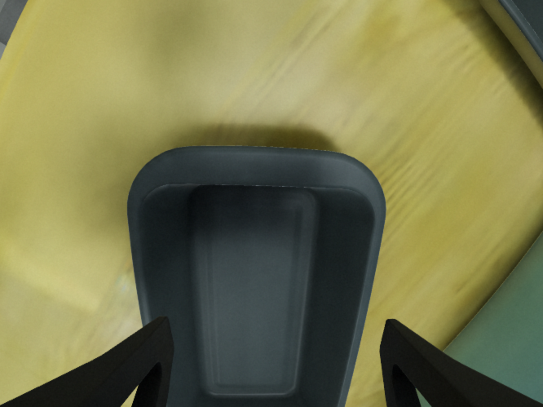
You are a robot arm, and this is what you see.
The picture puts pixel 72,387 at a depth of 2.4in.
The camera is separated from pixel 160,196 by 7.5in.
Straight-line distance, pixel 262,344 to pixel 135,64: 8.5in.
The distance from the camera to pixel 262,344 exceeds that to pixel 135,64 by 2.8in.
